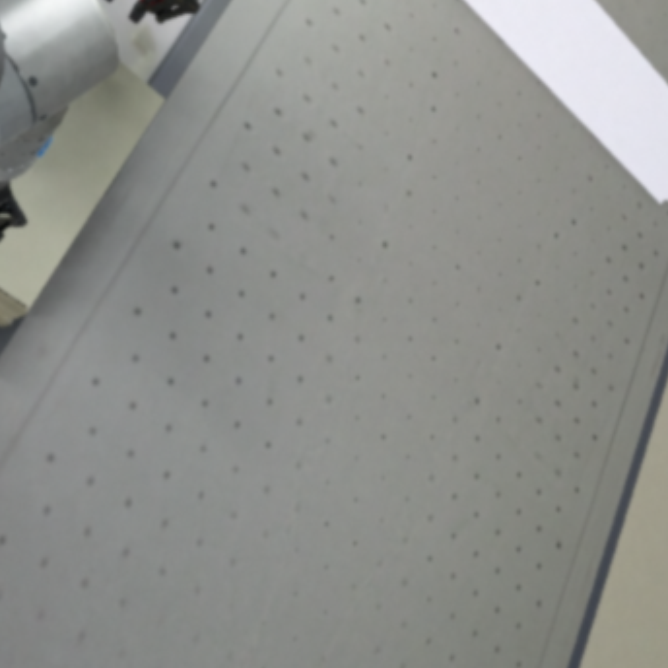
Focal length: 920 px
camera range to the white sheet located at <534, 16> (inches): 50
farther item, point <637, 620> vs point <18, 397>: point <637, 620>
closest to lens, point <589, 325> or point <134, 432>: point <134, 432>
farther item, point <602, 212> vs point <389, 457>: point <602, 212>
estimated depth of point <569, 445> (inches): 46
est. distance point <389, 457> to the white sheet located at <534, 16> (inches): 26
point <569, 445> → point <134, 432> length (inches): 23
